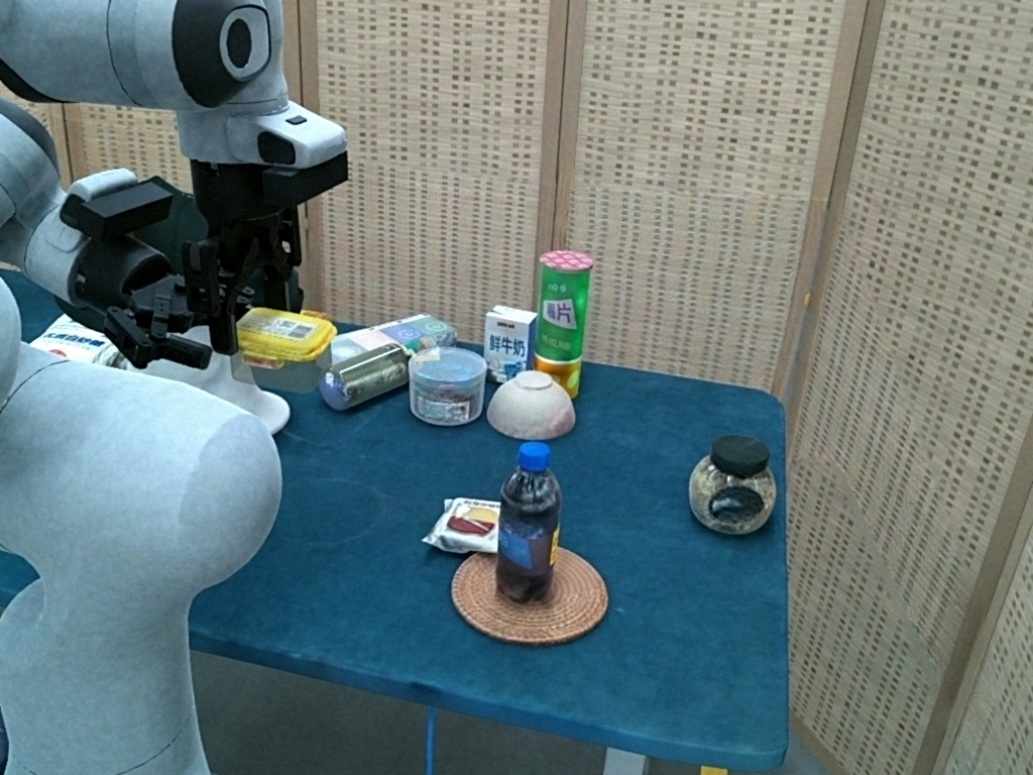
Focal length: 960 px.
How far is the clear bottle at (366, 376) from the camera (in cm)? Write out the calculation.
Actual size ≈ 5.8 cm
Opposite edges: (358, 355), (375, 395)
Size in the image = √((375 - 358)² + (395 - 355)²) = 43 px
Distance from the camera = focal length · actual size / size in the image = 960 · 5.8 / 43 = 129.5 cm
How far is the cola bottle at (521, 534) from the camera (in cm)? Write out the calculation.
Actual size ≈ 5.7 cm
Opposite edges: (498, 533), (557, 537)
Size in the image = √((557 - 498)² + (537 - 533)²) = 59 px
Distance from the camera = focal length · actual size / size in the image = 960 · 5.7 / 59 = 92.7 cm
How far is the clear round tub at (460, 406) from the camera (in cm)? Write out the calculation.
Actual size ≈ 9.6 cm
Opposite edges: (410, 399), (483, 402)
Size in the image = √((483 - 410)² + (402 - 399)²) = 73 px
Distance from the camera = focal length · actual size / size in the image = 960 · 9.6 / 73 = 126.2 cm
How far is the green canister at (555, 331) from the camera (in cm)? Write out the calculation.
Actual size ≈ 6.6 cm
Opposite edges: (535, 330), (584, 334)
Size in the image = √((584 - 535)² + (334 - 330)²) = 49 px
Distance from the camera = focal length · actual size / size in the image = 960 · 6.6 / 49 = 129.3 cm
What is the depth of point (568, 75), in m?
1.532
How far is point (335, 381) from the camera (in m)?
1.254
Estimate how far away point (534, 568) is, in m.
0.918
